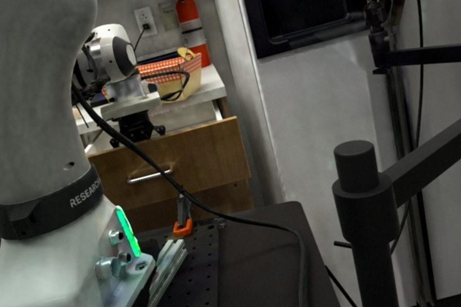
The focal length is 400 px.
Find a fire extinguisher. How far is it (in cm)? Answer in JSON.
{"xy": [189, 34], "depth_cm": 159.4}
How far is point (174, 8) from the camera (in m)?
1.66
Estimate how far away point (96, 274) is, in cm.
42.9
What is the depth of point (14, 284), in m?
0.40
